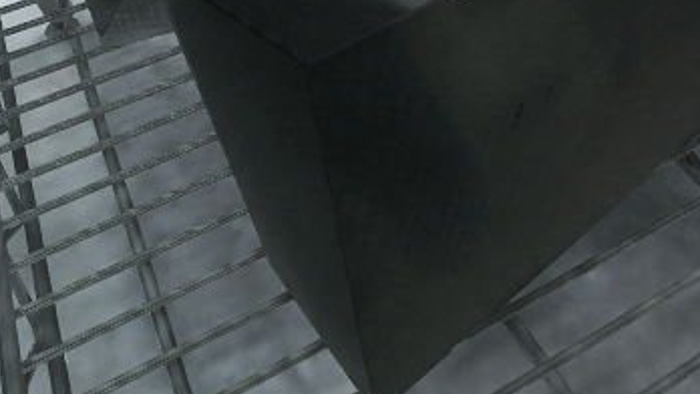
- Is the surface at (x=143, y=83) in front of the surface at (x=487, y=240), as seen from the camera? (Y/N)
- N
- What's the range from the camera to the surface at (x=79, y=328)?
- 32.9 cm
- Depth estimate for the surface at (x=351, y=71), please.
- 8.6 cm
- Where along the depth axis is the surface at (x=180, y=324), counting from the camera?
- 32.5 cm
